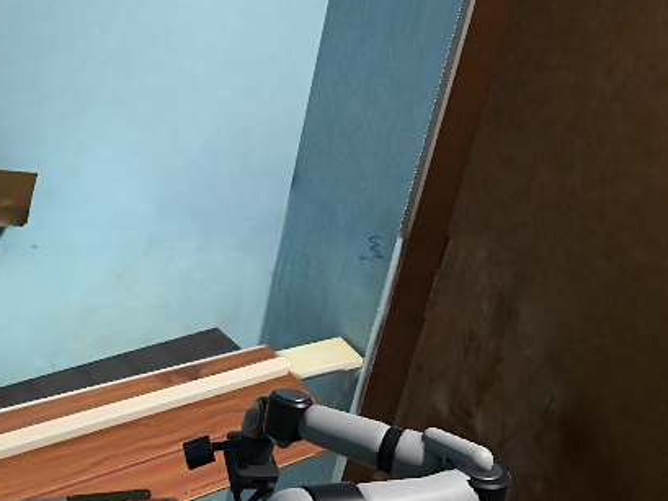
Question: What's the distance to the point at x=505, y=62 from the camera position? [m] Just the number.
Answer: 1.65

Question: How far off is the wide cream board near x=324, y=359 from whoever took this picture? [m] Just the number.
Answer: 1.90

Question: Work out how far the point at x=508, y=425 is from the point at x=196, y=403. [m] Just the number.
Answer: 0.64

Question: Between the point at x=494, y=431 and the point at x=213, y=430, how far is it? [m] Just the number.
Answer: 0.59

